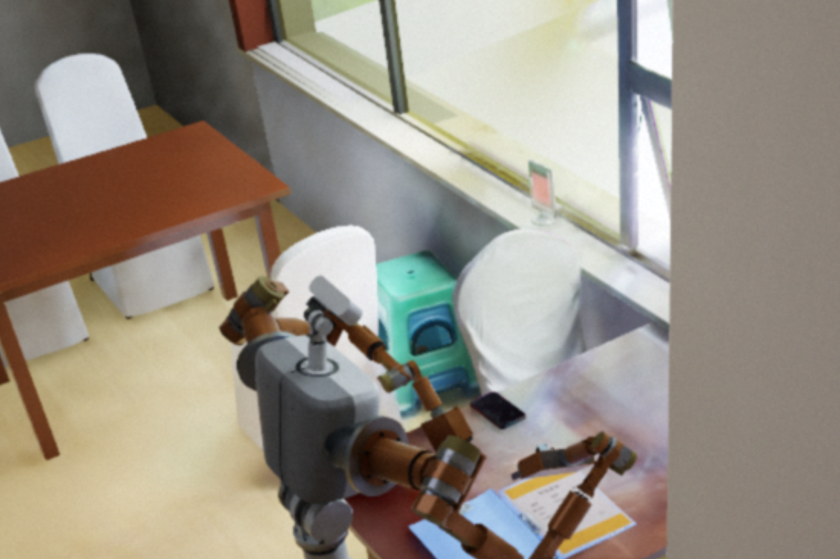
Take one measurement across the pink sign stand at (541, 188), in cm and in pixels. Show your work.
Real size ≈ 21.2 cm
Endpoints: (540, 163), (544, 225)
Size in pixels = √((544 - 540)² + (225 - 163)²) = 62 px
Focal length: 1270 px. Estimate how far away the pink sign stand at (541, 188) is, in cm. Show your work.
Depth = focal length × real size / size in pixels = 1270 × 21.2 / 62 = 434.3 cm
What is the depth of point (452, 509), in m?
2.491
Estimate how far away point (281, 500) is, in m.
2.894
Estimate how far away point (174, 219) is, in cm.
454.5
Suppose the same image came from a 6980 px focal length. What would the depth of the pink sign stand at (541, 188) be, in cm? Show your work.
Depth = focal length × real size / size in pixels = 6980 × 21.2 / 62 = 2386.7 cm
